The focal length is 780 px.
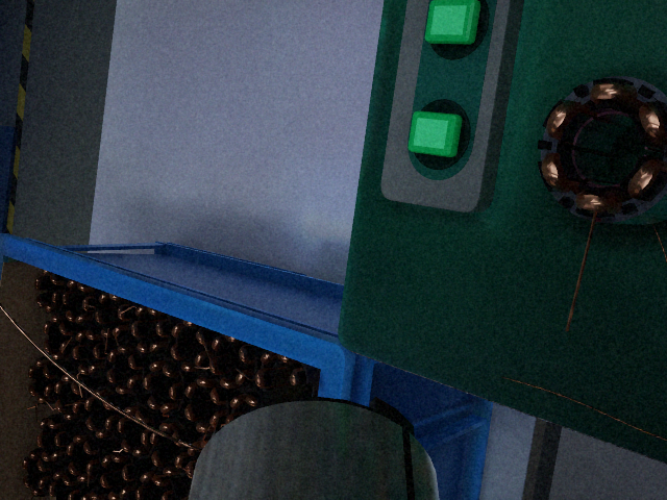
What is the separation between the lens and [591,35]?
233 mm

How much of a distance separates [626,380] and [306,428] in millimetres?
150

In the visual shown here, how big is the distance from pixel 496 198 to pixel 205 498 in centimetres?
17.3

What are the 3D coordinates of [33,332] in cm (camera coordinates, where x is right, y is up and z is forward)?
(-23.1, -6.4, 60.5)

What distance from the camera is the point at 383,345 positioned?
0.285 meters

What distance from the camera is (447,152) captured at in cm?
24.9

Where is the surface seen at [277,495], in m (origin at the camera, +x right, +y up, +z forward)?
(-0.007, -0.030, 0.097)

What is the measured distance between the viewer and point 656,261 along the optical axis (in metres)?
0.220

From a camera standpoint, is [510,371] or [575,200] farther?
[510,371]

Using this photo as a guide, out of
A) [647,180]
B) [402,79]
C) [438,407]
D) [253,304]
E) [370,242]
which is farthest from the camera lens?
[253,304]

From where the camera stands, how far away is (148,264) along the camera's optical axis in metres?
0.622

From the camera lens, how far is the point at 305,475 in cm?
9.9

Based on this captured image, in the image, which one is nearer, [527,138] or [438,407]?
[527,138]

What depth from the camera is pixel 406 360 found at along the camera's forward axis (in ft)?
0.911

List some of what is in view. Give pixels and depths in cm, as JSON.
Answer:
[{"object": "green machine button", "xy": [429, 136], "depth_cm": 25.3}]

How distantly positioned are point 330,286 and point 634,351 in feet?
1.203

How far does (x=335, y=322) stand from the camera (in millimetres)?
480

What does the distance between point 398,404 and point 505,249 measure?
0.652 ft
